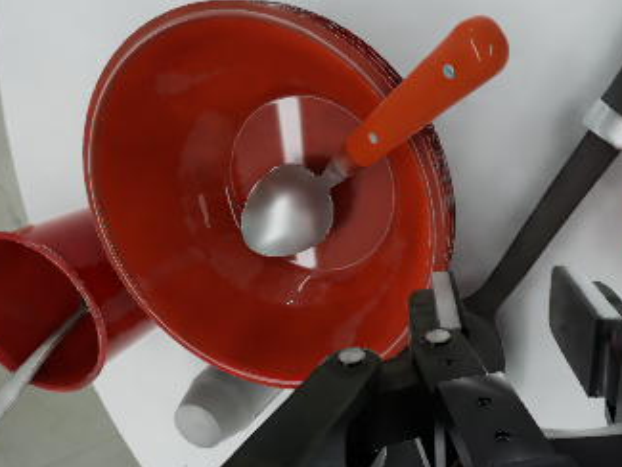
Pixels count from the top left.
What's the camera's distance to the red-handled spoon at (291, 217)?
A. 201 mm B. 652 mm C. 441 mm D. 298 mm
D.
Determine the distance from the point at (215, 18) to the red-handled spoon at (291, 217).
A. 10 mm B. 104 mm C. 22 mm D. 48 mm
B.
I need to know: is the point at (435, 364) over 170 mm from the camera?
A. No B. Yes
A.
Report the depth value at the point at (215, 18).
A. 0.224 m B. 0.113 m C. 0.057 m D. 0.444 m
A.
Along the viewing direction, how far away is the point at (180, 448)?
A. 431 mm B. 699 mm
A.
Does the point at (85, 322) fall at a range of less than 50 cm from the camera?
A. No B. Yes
B.
